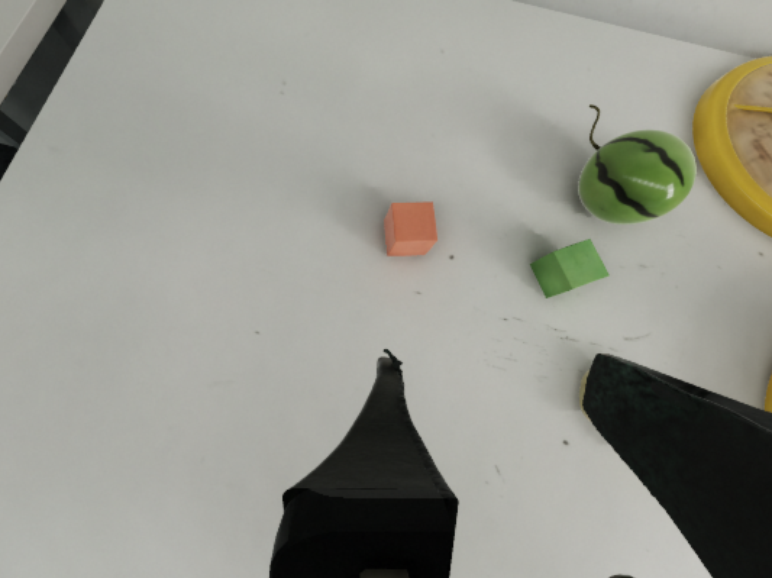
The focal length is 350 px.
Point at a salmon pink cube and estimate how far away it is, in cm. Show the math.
Pixel: (403, 220)
Edges: (409, 203), (411, 254)
Size in the image = √((411 - 409)² + (254 - 203)²) = 51 px
Actual size ≈ 4.4 cm
Depth = focal length · actual size / size in the image = 350 · 4.4 / 51 = 30.2 cm
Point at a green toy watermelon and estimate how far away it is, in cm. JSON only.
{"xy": [616, 186], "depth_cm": 27.6}
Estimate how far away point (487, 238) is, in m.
0.32
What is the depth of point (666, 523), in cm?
26.7
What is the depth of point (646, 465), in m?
0.09
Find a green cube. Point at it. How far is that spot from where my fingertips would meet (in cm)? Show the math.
Where the fingertips would meet: at (490, 377), depth ≈ 11.4 cm
Green cube: at (549, 270), depth ≈ 29.2 cm
Ahead = object depth - fingertip depth = 29.2 - 11.4 = 17.8 cm
Right of the fingertips ≈ 12.9 cm
Down from the fingertips ≈ -4.6 cm
Total distance = √(ahead² + right² + down²) = √(17.8² + 12.9² + (-4.6)²) = 22.5 cm
